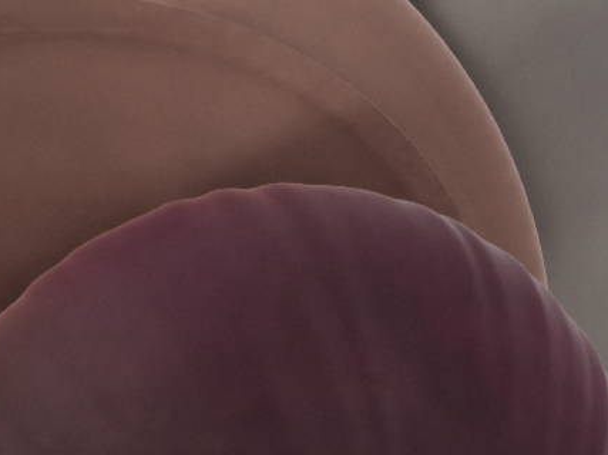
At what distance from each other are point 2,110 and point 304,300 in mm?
62

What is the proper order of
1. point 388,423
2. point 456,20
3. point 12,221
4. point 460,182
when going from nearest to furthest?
point 388,423
point 12,221
point 460,182
point 456,20

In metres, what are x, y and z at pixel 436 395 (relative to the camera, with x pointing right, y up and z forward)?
(0.010, -0.013, 0.068)

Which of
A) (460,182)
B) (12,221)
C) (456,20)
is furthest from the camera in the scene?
(456,20)

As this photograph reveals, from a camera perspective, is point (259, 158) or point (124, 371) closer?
point (124, 371)

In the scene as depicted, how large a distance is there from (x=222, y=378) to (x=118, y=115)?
6.4 centimetres

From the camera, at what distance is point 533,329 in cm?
7.7

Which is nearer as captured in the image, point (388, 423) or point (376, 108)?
point (388, 423)

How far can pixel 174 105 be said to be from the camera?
12.3 centimetres

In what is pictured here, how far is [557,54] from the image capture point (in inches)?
7.19

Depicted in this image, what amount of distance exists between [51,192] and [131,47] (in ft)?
0.073

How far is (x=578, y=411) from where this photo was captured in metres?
0.076

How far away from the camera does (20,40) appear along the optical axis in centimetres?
11.3

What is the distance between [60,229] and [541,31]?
4.31 inches

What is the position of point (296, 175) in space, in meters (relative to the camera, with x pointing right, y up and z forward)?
(-0.001, 0.008, 0.134)

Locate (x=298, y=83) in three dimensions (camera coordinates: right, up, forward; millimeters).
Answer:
(-1, 21, 130)

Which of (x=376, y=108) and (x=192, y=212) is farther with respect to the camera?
(x=376, y=108)

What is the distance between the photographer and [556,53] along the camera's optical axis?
18.3 cm

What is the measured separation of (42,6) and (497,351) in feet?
0.240

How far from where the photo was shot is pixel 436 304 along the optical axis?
0.073m

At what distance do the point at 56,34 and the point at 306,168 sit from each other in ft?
0.136

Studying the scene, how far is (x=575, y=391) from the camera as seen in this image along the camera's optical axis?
7.7cm

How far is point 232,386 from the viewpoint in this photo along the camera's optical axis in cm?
6.5
